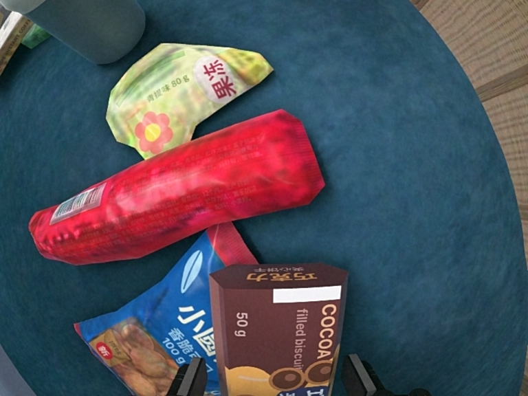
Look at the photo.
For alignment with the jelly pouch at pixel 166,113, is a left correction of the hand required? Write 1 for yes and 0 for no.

1

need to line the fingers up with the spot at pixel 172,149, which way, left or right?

Left.

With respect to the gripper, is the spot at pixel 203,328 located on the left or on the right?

Left.

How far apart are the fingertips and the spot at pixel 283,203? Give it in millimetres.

103 millimeters.

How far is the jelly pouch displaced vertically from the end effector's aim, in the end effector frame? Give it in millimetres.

160 millimeters up.

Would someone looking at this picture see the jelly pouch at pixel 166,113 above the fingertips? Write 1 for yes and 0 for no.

1.

